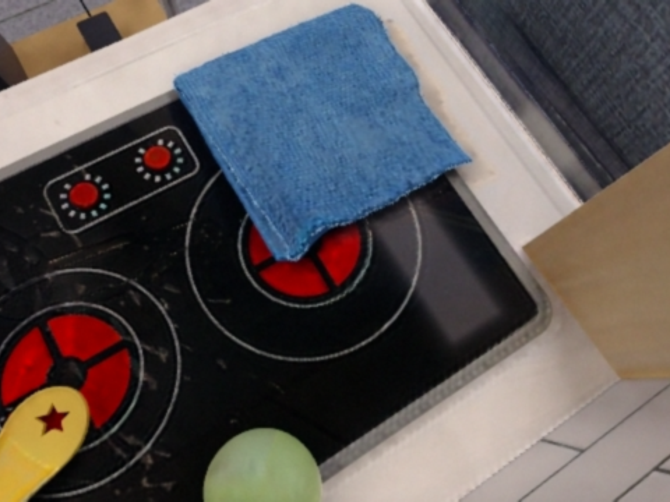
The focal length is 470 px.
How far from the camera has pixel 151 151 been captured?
0.225m

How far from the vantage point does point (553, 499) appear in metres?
0.146

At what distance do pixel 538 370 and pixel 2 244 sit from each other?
0.807 feet

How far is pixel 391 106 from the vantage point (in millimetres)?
230

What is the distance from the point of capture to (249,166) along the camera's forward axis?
8.49 inches

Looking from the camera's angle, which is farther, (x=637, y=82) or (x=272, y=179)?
(x=637, y=82)

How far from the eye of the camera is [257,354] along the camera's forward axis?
7.96 inches

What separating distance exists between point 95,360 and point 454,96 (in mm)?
213

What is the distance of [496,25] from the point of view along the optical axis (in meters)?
0.337

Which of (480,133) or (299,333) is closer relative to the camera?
(299,333)

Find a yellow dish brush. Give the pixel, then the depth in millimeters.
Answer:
(20, 449), 185 millimeters

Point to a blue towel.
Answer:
[304, 119]

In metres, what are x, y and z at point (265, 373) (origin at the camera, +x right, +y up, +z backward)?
(-0.029, -0.052, -0.200)

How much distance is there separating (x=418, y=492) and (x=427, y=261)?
0.099 m

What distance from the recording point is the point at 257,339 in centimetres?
20.4

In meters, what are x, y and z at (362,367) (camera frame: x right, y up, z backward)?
(0.012, -0.050, -0.201)

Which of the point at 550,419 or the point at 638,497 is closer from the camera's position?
the point at 638,497

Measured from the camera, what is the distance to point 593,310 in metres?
0.196

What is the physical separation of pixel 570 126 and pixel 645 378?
197 mm
